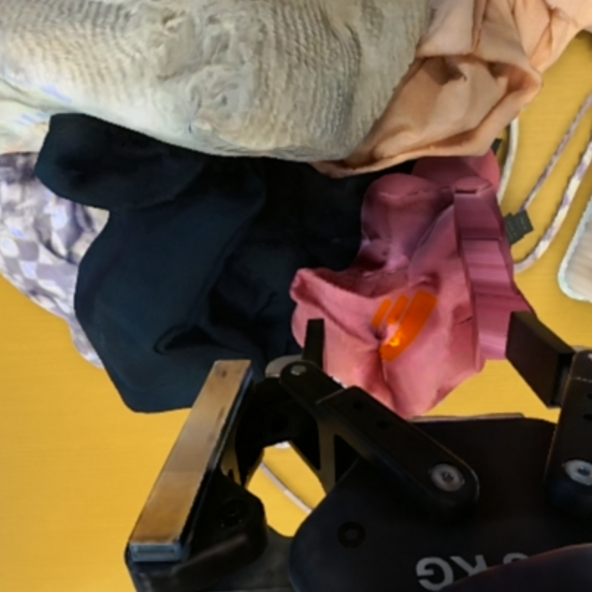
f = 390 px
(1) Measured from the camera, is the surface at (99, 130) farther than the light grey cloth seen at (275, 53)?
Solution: Yep
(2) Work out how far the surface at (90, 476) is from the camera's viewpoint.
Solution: 432mm or so.
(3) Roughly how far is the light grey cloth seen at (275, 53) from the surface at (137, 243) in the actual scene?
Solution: ~125mm
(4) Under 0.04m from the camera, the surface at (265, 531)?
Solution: Nope
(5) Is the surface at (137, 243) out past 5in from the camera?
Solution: Yep
